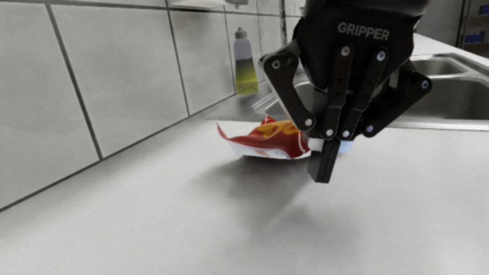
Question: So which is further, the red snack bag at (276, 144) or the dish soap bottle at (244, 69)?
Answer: From the camera's viewpoint, the farther of the red snack bag at (276, 144) and the dish soap bottle at (244, 69) is the dish soap bottle.

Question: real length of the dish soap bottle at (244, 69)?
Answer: The estimated length of the dish soap bottle at (244, 69) is 133 mm.

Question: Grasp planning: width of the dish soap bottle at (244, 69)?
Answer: The real-world width of the dish soap bottle at (244, 69) is close to 49 mm.

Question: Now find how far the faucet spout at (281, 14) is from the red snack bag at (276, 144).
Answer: Measured in 3D, the distance from the red snack bag at (276, 144) to the faucet spout at (281, 14) is 642 mm.

